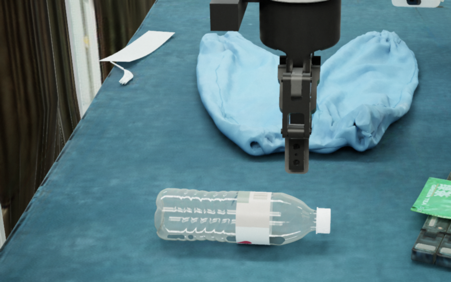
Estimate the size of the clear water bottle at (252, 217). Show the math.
Physical size ≈ 19.6 cm
Opposite edges: (155, 213), (316, 220)
Size in the image = √((316 - 155)² + (220 - 213)²) = 161 px
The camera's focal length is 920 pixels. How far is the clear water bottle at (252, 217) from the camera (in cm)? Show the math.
Distance from the camera = focal length × physical size / size in the image = 920 × 19.6 / 161 = 112.0 cm
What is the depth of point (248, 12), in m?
2.047
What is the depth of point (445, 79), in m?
1.638
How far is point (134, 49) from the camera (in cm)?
182.9
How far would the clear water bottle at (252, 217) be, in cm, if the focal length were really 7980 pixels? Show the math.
Distance from the camera = focal length × physical size / size in the image = 7980 × 19.6 / 161 = 971.5 cm
